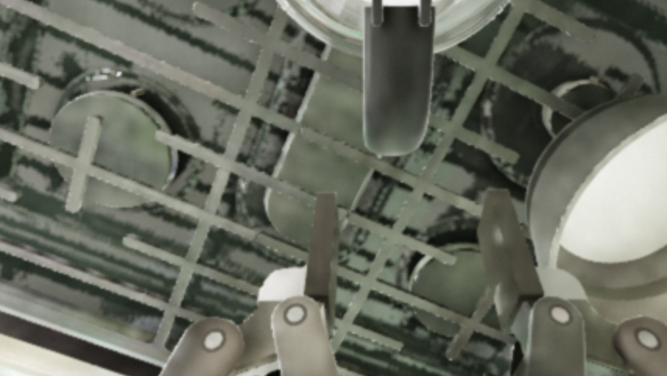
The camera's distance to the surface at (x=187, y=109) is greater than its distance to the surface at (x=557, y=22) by 11.6 cm.
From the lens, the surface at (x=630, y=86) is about 28.4 cm away.
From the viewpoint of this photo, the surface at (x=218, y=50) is 36.6 cm away.
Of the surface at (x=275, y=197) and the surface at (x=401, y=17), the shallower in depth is the surface at (x=401, y=17).
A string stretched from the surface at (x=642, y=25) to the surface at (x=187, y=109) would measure 40.1 cm.
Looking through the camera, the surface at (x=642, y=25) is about 31.9 cm away.
